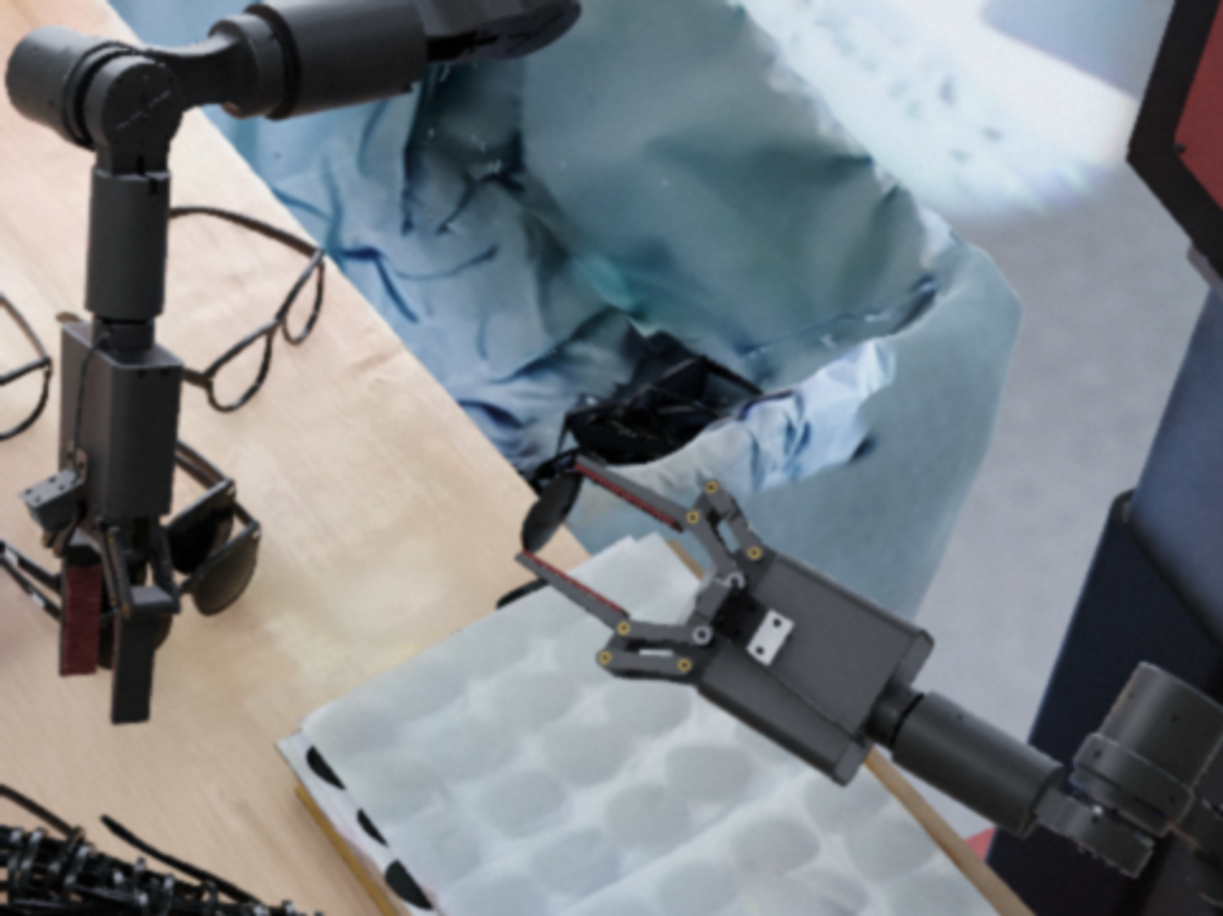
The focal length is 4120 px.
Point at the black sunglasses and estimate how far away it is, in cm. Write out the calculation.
Location: (214, 595)
Edge pixels: (197, 608), (257, 520)
Size in pixels = √((257 − 197)² + (608 − 520)²) = 107 px
Real size ≈ 7.0 cm
Distance from the camera = focal length × real size ÷ size in pixels = 4120 × 7.0 ÷ 107 = 269.5 cm
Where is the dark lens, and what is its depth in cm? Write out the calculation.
Location: (539, 518)
Edge pixels: (525, 547), (577, 469)
Size in pixels = √((577 − 525)² + (547 − 469)²) = 94 px
Real size ≈ 5.3 cm
Distance from the camera = focal length × real size ÷ size in pixels = 4120 × 5.3 ÷ 94 = 232.3 cm
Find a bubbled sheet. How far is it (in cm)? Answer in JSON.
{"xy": [742, 886], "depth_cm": 256.3}
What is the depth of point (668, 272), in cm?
331.5
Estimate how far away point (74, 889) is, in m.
2.445
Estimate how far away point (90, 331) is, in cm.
244.1
